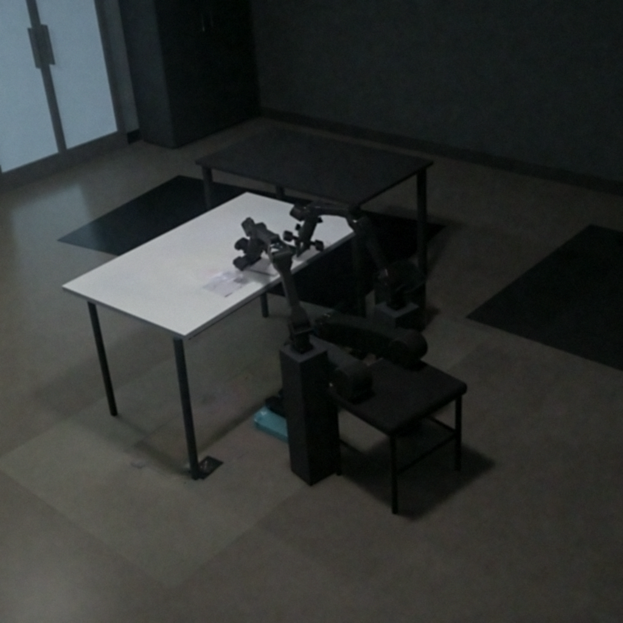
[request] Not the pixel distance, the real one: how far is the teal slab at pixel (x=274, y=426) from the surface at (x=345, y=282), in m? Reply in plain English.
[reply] approx 1.48 metres
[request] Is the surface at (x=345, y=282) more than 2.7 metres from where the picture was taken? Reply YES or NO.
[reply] YES
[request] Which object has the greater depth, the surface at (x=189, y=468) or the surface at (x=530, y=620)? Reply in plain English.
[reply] The surface at (x=189, y=468) is the farther one.
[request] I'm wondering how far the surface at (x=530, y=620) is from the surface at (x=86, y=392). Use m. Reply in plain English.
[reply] Straight line: 2.48 metres.
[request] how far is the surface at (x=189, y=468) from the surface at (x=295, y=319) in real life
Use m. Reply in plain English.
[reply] Close to 0.94 metres.
